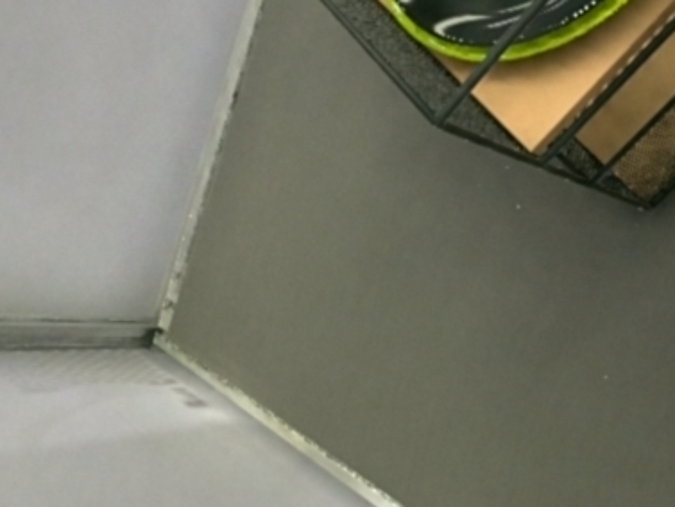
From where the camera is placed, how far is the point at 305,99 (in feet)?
2.112

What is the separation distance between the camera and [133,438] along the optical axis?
58.9 cm

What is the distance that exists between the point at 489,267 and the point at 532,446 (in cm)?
11.7

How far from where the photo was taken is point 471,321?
528mm

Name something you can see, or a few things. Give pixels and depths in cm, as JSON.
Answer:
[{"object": "green plate", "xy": [573, 31], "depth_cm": 29.4}]

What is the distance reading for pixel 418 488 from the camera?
548 mm

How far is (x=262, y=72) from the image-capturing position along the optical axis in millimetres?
682

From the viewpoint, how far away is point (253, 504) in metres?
0.554

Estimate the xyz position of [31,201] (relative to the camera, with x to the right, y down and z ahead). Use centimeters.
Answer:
(-29.1, -5.2, 67.4)

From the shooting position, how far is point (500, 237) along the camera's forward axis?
518 millimetres

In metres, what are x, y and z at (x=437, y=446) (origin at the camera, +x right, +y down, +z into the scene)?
(0.069, 0.130, 0.540)

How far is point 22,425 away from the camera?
0.551 m
